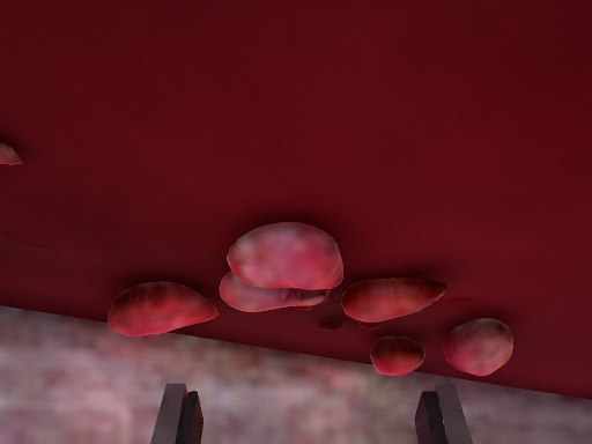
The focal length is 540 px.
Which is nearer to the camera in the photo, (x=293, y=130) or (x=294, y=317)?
(x=293, y=130)

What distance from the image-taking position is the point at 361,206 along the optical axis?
144 mm

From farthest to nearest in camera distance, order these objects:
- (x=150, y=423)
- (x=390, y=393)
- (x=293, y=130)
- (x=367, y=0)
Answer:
1. (x=390, y=393)
2. (x=150, y=423)
3. (x=293, y=130)
4. (x=367, y=0)

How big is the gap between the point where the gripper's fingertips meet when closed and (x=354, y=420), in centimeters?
11.8

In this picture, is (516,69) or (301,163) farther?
(301,163)

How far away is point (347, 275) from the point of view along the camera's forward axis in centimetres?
17.6

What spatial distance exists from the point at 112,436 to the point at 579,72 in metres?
0.177

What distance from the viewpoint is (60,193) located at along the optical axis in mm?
139

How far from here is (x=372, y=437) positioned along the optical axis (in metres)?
0.227

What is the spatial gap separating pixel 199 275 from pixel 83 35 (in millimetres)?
93

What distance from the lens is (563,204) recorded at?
0.143m

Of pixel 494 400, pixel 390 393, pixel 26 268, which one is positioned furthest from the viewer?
pixel 494 400

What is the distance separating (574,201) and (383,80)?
0.069 metres

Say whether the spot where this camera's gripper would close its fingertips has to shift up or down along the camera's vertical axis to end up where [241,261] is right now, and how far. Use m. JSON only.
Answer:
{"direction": "up", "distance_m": 0.030}

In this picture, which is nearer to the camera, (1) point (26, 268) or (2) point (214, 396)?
(1) point (26, 268)

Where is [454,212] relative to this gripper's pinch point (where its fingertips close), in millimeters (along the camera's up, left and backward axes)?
(43, -40, -26)

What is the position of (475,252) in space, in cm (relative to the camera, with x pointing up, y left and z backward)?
(-0.9, -5.4, -16.4)

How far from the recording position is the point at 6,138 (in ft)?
0.400

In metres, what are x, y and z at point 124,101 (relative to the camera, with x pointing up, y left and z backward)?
(0.025, 0.036, -0.113)

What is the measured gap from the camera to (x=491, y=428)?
0.837 feet

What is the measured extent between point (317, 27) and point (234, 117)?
28 mm

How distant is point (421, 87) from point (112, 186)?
7.9 cm

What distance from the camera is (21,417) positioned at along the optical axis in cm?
17.8

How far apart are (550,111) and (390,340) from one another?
12.2 cm

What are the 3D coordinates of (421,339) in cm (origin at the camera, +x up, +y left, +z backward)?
(-4.8, -5.1, -22.2)

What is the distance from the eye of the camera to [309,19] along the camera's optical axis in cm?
9.6

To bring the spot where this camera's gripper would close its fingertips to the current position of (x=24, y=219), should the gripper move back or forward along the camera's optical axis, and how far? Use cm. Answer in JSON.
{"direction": "forward", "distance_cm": 2.9}
